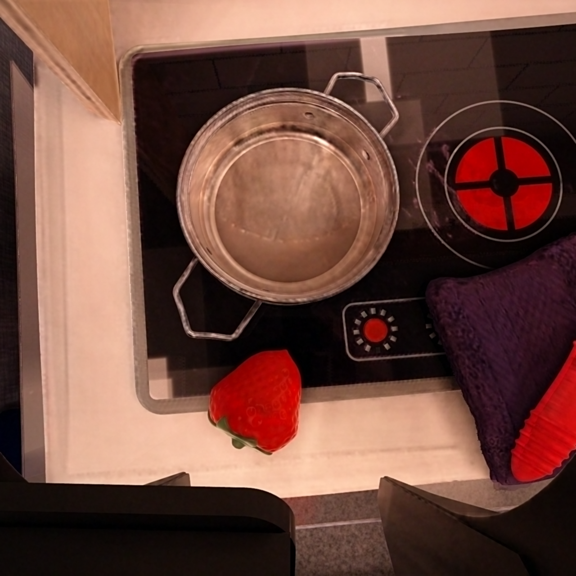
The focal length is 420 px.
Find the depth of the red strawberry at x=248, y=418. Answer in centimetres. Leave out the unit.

17.1

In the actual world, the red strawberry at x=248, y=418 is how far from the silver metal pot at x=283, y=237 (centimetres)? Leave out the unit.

9.2

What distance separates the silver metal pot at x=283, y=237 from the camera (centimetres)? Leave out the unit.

21.7

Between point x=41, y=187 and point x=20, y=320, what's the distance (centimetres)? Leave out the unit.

7.2

